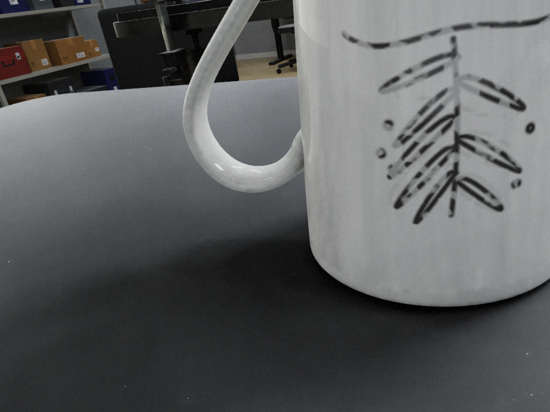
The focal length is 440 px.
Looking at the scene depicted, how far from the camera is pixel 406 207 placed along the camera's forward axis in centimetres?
11.0

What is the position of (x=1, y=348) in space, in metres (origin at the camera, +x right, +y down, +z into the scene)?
(-0.082, 0.043, 0.137)

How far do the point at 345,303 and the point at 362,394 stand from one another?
3.3 centimetres

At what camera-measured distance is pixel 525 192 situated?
0.11 m

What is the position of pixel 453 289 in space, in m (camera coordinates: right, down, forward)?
(0.047, 0.022, 0.116)

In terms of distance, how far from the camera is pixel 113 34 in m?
1.64

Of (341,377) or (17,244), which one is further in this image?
(17,244)

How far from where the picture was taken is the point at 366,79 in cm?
10.3

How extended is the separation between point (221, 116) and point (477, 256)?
282 millimetres

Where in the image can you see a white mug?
(491, 141)

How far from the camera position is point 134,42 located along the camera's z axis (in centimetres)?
166.5

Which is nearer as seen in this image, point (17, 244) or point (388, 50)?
point (388, 50)

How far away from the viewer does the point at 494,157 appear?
101 millimetres

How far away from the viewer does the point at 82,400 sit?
113 millimetres

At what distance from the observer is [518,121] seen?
3.88 inches

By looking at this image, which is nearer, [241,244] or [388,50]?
[388,50]

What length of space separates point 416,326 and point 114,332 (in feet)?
0.29

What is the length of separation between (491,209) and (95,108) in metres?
0.45
